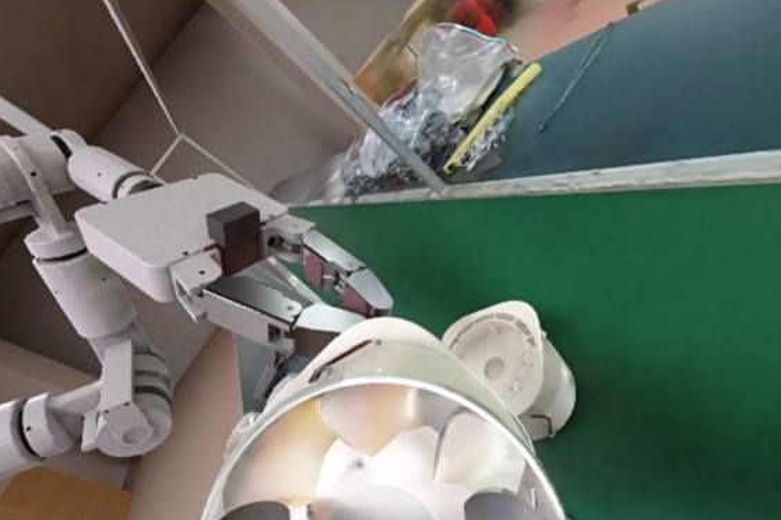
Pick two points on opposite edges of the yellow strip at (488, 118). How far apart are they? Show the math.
True size: about 34.4 cm
Opposite edges: (444, 170), (536, 64)
Apparent size = sqrt((536 - 444)^2 + (170 - 64)^2) = 140 px
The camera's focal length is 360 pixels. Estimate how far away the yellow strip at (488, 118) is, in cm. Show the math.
Depth = focal length * true size / apparent size = 360 * 34.4 / 140 = 88.5 cm
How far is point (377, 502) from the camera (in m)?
0.12
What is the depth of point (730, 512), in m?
0.27
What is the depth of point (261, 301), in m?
0.27
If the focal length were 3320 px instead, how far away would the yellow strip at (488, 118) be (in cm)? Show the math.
Depth = focal length * true size / apparent size = 3320 * 34.4 / 140 = 815.8 cm
